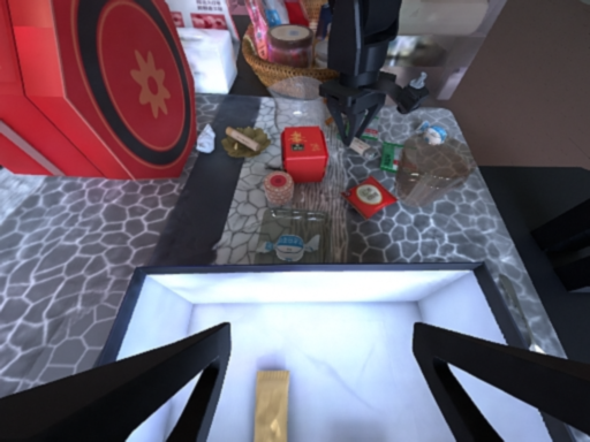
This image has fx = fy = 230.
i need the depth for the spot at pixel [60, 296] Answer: approximately 11.1 in
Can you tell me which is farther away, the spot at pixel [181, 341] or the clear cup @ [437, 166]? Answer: the clear cup @ [437, 166]
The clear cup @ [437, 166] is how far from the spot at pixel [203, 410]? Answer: approximately 15.7 in
